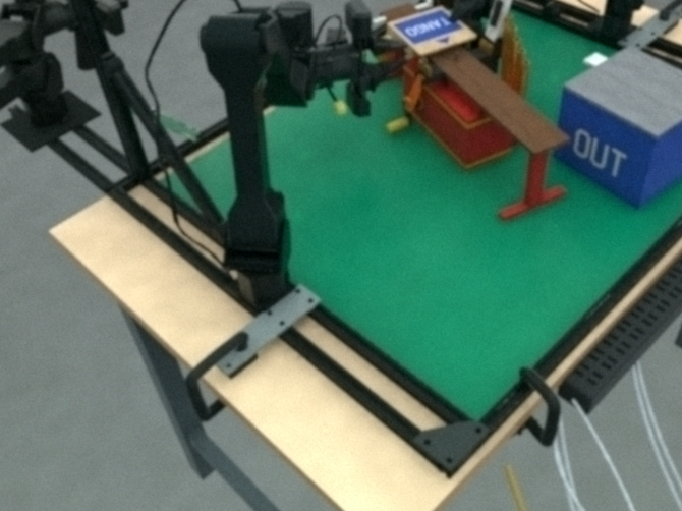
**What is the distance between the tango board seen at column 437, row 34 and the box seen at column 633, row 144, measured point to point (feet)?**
1.2 ft

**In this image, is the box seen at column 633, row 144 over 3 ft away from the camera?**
yep

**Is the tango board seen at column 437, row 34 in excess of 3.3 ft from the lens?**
yep

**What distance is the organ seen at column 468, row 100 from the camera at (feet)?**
4.1 ft

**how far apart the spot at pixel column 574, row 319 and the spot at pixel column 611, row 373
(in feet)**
0.3 ft

